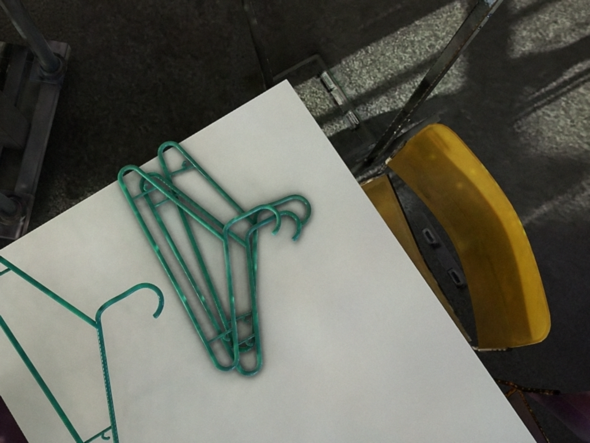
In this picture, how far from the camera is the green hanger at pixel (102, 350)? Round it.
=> The camera is separated from the green hanger at pixel (102, 350) by 1.0 m.
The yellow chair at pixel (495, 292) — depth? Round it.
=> Along the camera's viewing axis, the yellow chair at pixel (495, 292) is 1.4 m out.
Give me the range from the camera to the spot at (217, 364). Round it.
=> The estimated depth of the spot at (217, 364) from the camera is 1.1 m.
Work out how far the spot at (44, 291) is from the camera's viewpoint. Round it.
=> The distance from the camera to the spot at (44, 291) is 1.0 m.
